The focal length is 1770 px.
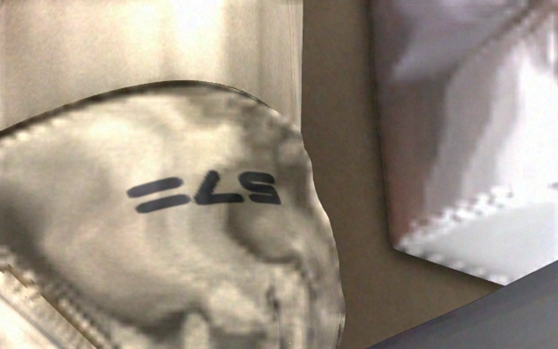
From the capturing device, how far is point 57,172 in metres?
0.58

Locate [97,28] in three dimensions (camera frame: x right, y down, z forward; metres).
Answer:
(-0.061, -0.049, 0.594)

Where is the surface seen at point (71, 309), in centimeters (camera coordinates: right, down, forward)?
(-6.7, 4.4, 57.5)

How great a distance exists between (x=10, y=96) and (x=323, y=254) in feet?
0.44

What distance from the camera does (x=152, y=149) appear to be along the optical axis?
0.60m

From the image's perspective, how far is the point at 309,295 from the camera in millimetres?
599

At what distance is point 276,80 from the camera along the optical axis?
0.66 meters

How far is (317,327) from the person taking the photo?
60.5 cm

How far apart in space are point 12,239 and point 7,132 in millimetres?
36

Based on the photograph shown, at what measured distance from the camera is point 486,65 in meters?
0.81

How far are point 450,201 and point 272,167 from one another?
183 mm

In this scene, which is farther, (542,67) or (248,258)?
(542,67)

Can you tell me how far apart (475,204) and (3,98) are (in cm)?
27.5

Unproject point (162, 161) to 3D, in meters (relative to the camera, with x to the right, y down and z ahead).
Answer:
(-0.039, -0.004, 0.597)

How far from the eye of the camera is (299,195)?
647 mm

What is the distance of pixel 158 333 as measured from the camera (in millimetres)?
574

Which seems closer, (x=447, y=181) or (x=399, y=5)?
(x=447, y=181)

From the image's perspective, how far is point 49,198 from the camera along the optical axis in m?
0.58

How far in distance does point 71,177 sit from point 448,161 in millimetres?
266

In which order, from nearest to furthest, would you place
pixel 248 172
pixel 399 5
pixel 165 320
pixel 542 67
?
pixel 165 320, pixel 248 172, pixel 542 67, pixel 399 5

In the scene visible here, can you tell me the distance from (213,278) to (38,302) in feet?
0.19

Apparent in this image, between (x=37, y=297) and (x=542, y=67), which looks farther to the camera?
(x=542, y=67)

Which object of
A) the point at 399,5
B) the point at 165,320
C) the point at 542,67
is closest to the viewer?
the point at 165,320
